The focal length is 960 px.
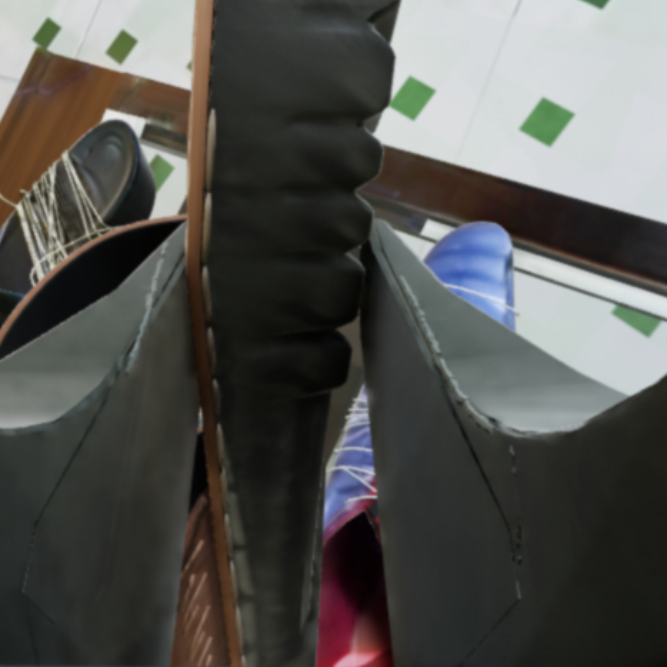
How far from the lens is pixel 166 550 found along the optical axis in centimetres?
11.8

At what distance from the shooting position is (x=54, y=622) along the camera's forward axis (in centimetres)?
6.9

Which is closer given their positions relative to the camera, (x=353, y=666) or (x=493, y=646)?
(x=493, y=646)

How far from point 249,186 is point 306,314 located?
0.022 meters

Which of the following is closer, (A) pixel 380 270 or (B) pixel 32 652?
(B) pixel 32 652

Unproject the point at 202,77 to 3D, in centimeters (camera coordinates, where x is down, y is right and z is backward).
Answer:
(-2.8, -1.5, -10.5)

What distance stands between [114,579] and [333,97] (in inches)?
2.22

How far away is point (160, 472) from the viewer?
111 millimetres

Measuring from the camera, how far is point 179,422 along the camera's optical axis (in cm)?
12.3

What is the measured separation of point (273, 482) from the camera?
0.151 metres

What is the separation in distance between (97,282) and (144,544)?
112 millimetres

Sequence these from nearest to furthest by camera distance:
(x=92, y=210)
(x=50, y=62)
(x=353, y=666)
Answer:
(x=353, y=666) → (x=92, y=210) → (x=50, y=62)

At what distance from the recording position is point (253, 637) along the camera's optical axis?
0.170 metres

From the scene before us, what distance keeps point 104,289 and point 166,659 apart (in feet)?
0.341

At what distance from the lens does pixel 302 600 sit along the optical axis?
0.171m

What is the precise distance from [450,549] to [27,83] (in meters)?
0.627

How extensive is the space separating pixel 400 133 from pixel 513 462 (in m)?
0.981

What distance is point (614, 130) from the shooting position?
910 mm

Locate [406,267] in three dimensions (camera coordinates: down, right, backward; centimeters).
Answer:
(-0.8, 0.9, -12.0)

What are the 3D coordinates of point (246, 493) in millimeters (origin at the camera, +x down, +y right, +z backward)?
(25, -14, -150)

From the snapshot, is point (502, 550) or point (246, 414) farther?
point (246, 414)

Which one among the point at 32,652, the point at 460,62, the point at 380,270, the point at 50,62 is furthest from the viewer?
the point at 460,62

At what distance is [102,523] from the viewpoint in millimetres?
83
